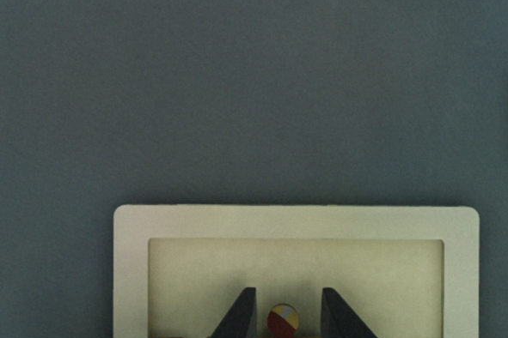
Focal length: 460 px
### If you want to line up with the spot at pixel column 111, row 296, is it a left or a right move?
Left

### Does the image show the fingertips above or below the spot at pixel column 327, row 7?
Below

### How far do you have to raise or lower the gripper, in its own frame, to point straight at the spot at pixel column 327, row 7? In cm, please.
Up: 7.2 cm

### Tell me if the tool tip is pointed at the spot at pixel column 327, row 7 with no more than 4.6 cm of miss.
No

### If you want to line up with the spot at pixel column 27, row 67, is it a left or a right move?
Left

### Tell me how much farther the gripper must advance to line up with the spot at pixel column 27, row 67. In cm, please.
4.6 cm

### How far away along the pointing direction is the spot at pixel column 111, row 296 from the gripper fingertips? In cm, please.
1.5 cm

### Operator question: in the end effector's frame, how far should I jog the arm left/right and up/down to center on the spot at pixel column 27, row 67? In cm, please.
Left: 8.2 cm / up: 5.5 cm

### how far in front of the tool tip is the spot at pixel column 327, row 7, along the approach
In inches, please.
2.1 in

